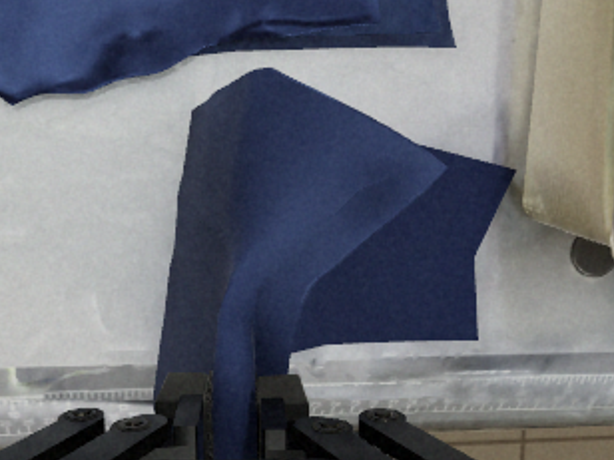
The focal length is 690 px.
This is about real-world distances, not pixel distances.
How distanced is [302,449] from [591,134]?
214 mm

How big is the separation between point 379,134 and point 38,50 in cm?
19.9

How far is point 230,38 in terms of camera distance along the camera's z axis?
305 millimetres

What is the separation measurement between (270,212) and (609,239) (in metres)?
0.161

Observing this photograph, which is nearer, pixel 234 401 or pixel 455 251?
pixel 234 401

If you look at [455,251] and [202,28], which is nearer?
[202,28]

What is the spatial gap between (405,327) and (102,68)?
18.6 centimetres

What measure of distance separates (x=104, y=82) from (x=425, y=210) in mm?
160

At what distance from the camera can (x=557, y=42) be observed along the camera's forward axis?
30.3 cm

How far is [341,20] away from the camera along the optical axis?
31.5cm

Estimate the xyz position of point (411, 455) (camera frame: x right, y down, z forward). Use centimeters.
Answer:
(1.5, 3.2, 9.9)

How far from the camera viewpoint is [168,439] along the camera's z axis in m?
0.108

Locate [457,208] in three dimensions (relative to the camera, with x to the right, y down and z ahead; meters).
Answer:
(0.072, -0.010, 0.340)

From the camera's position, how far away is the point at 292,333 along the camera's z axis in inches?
5.32

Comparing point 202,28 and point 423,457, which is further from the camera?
point 202,28

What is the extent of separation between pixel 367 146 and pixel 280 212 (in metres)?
0.024

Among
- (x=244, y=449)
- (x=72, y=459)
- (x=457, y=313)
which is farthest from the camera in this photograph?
(x=457, y=313)

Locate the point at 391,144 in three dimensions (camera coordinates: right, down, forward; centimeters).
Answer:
(1.8, -1.8, 14.7)

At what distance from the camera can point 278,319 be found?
13.8 centimetres

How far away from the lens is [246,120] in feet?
0.553

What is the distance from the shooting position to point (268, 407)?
0.378ft

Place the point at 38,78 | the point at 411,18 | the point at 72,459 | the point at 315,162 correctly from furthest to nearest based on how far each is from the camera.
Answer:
the point at 411,18
the point at 38,78
the point at 315,162
the point at 72,459

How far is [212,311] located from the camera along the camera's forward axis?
20.3cm
